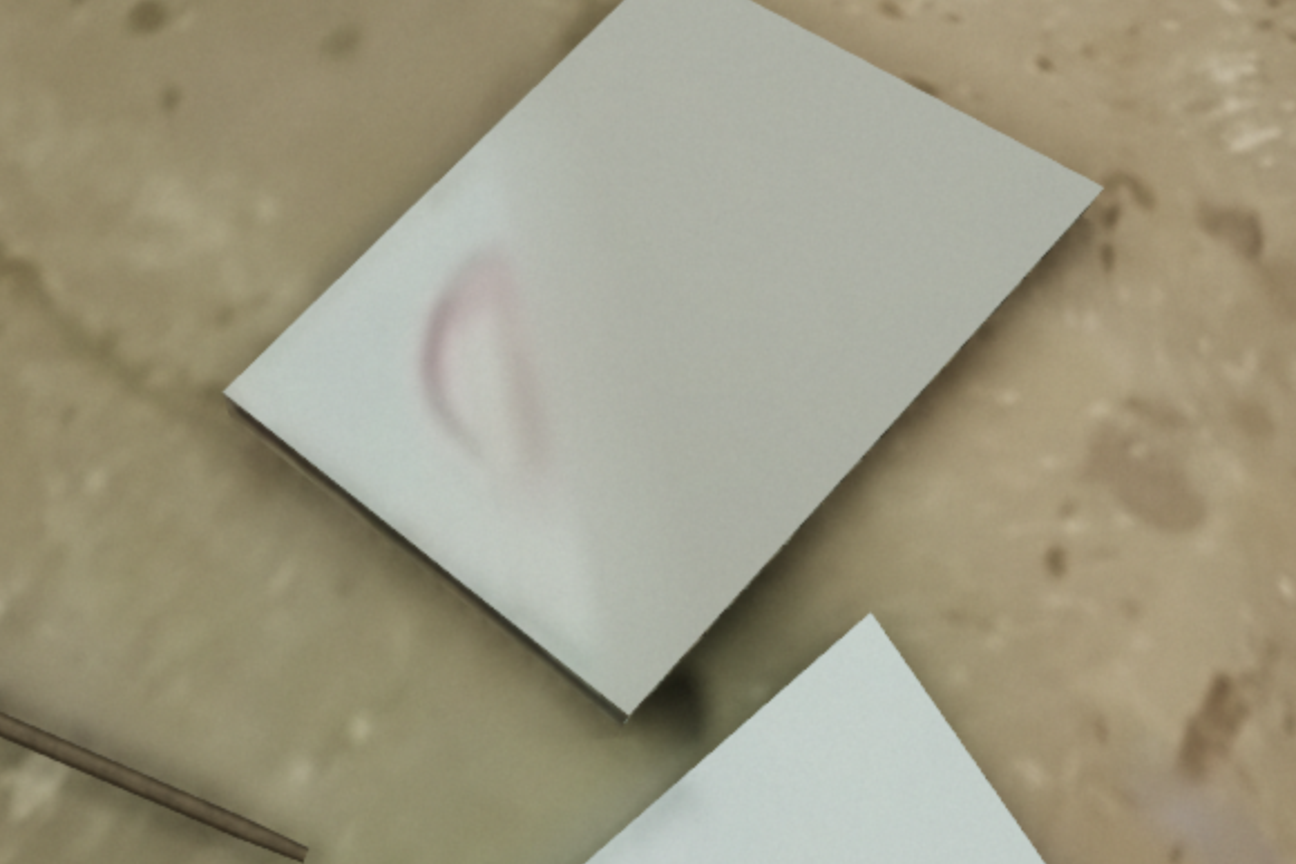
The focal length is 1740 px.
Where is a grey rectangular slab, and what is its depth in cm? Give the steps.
Location: (646, 407)
Opposite edges: (482, 137), (853, 470)
Span in pixels = √((853 − 482)² + (470 − 137)²) = 499 px
Actual span ≈ 12.8 cm
Depth = focal length × actual span / span in pixels = 1740 × 12.8 / 499 = 44.6 cm
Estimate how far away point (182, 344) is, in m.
0.44
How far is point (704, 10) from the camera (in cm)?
48.2
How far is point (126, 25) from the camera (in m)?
0.47
